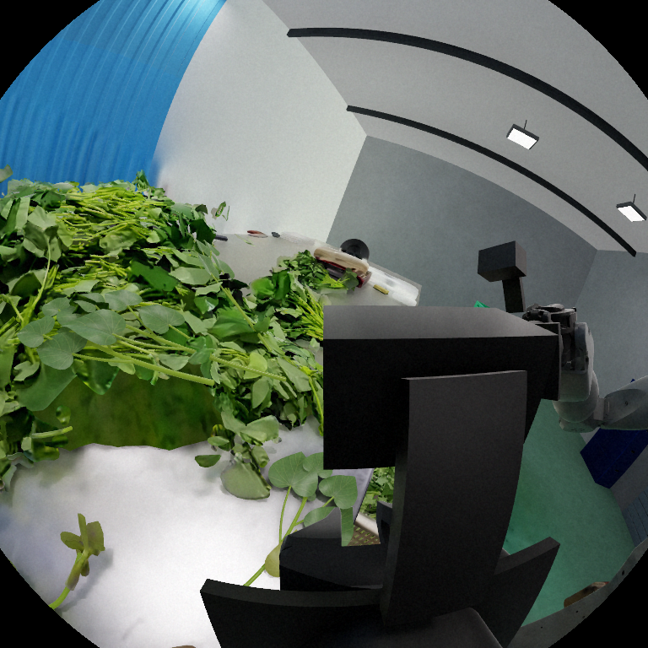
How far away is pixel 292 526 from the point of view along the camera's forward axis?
0.257m

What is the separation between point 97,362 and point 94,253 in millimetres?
286

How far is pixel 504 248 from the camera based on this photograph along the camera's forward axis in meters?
0.193

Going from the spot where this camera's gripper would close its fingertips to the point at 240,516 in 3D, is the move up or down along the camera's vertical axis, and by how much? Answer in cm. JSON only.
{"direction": "down", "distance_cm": 11.2}

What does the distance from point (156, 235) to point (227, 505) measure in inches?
18.22

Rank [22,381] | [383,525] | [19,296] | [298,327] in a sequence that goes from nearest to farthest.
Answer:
[383,525] → [22,381] → [19,296] → [298,327]

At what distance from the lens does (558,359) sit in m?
0.160

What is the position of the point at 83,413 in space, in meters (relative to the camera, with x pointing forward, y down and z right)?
(0.234, 0.113, -0.303)

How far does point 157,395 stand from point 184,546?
19.0 centimetres

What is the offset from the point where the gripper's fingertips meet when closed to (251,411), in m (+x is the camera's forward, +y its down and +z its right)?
(0.195, -0.001, -0.113)

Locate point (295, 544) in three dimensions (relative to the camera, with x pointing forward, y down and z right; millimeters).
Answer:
(66, 70, -9)

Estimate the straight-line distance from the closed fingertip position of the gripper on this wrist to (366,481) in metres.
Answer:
0.265

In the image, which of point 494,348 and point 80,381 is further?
point 80,381

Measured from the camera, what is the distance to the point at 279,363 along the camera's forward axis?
0.408 metres

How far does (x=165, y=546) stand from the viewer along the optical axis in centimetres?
18.0

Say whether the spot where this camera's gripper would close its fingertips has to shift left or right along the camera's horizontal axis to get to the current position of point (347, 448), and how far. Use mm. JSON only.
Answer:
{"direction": "left", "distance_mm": 16}

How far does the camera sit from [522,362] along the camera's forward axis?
0.121ft

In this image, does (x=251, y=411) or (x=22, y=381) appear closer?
(x=22, y=381)

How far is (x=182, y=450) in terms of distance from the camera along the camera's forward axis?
301mm

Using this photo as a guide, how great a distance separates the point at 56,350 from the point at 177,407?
0.174 metres

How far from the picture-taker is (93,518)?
159mm

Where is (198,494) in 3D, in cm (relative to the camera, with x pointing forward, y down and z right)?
(25.6, 20.3, -14.9)

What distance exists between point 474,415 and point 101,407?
385 mm

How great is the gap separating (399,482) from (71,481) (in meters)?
0.371

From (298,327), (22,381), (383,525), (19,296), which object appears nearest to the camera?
(383,525)

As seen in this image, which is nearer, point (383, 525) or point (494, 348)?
point (494, 348)

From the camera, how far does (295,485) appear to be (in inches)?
12.13
